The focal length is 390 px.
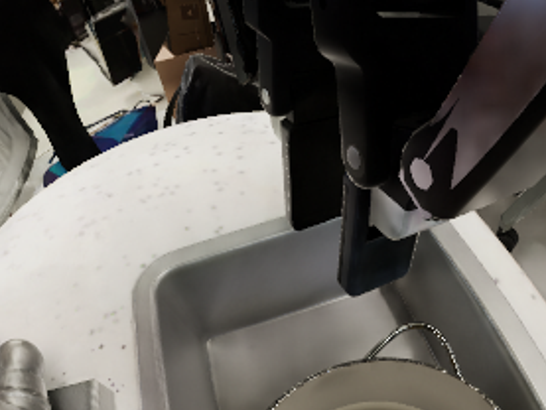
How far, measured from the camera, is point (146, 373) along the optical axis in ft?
0.56

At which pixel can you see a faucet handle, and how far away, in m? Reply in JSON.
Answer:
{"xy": [28, 359], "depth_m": 0.133}

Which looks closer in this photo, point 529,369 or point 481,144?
point 481,144

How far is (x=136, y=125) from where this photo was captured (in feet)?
4.78

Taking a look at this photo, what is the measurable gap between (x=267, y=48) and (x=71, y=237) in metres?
0.23

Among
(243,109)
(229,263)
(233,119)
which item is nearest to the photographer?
(229,263)

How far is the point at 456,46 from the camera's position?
0.07m

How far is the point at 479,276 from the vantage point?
18.1 centimetres

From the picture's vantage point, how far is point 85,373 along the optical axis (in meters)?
0.18

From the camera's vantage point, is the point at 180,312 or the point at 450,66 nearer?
the point at 450,66

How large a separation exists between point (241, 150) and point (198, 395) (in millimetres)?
181

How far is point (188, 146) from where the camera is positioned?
0.32 m

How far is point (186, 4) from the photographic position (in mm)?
1170

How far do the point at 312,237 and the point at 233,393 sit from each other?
0.357ft

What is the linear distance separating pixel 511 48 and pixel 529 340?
0.17 m

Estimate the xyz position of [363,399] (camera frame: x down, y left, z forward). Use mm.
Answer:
(103, -50, 189)

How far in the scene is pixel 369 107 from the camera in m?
0.07

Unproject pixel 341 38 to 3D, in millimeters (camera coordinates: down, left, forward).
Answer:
(-28, -11, 61)
